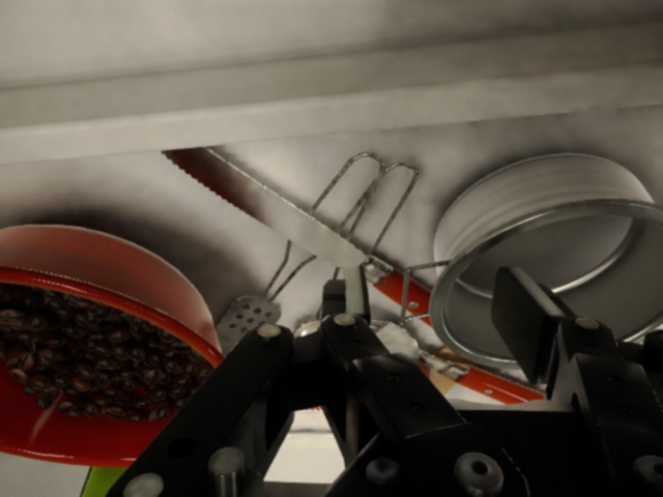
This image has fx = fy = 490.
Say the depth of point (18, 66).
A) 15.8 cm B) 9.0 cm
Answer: A
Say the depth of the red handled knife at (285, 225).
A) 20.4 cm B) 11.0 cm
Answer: A
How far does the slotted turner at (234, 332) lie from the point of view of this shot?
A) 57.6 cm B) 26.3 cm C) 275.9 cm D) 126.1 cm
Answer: B
